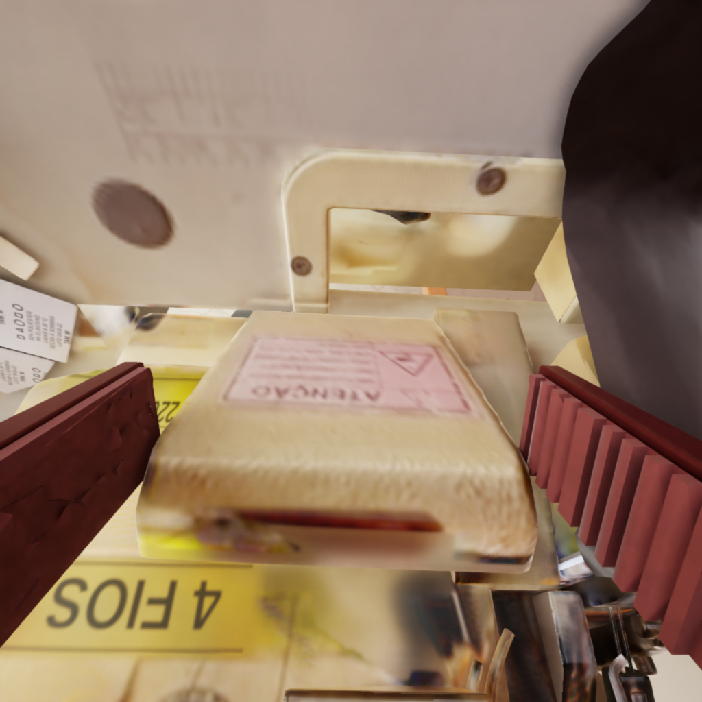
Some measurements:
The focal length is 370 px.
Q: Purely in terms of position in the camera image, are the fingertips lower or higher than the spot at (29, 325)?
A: lower
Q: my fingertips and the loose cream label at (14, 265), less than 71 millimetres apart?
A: no
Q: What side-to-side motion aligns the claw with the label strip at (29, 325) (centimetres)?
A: left 14.6
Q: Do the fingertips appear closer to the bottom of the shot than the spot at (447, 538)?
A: no
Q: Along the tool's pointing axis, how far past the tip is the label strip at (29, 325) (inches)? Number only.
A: 3.8
